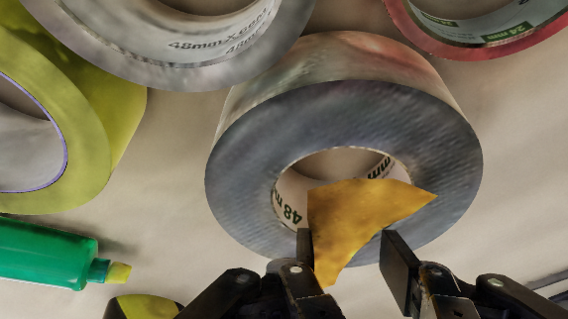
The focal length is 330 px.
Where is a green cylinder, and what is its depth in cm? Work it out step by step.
Pixel: (27, 257)
Endpoints: (40, 285), (49, 227)
Size in pixels = sqrt((49 - 40)^2 + (285 - 227)^2) = 59 px
Actual size: about 4.4 cm
Distance = focal length * actual size / size in pixels = 330 * 4.4 / 59 = 24.6 cm
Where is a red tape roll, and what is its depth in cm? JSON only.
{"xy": [558, 8], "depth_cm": 13.1}
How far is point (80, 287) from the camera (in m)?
0.261
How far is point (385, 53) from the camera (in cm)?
14.4
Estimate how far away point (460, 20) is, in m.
0.155
